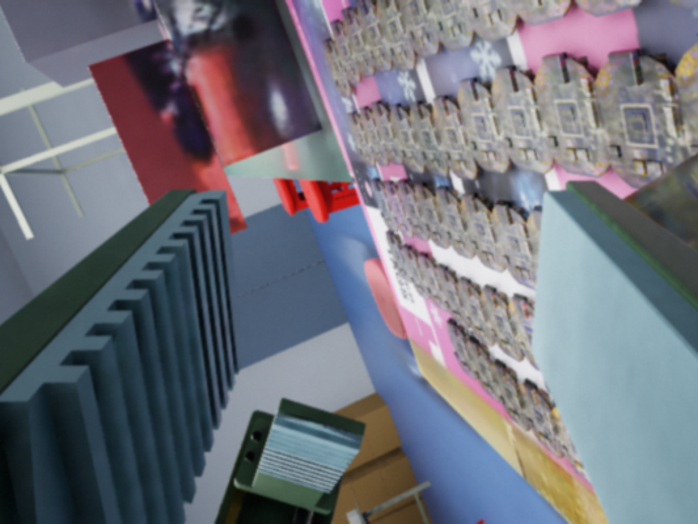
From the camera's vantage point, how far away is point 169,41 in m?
0.965

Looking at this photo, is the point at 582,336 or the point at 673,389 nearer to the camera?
the point at 673,389

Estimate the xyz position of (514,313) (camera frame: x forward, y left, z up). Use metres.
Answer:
(0.470, -0.120, -0.037)

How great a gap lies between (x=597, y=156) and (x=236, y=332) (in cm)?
25.9

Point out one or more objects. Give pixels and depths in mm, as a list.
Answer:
- dark red block (237,79): 998 mm

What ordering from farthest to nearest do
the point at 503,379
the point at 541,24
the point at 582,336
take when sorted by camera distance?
the point at 503,379
the point at 541,24
the point at 582,336

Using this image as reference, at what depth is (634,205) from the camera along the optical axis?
11.9 cm

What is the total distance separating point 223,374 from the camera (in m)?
0.078

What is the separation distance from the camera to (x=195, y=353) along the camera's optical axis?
6.7 cm

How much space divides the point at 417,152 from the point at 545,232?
0.461m

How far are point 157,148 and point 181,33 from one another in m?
0.174

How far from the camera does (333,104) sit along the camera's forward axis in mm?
752

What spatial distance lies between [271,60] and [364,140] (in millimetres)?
419

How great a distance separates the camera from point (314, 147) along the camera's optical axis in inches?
45.78

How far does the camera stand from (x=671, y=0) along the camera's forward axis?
0.742 feet

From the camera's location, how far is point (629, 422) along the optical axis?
2.09 inches

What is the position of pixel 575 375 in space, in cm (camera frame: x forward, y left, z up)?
(6.8, -2.4, -1.2)

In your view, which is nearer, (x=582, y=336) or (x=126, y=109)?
(x=582, y=336)
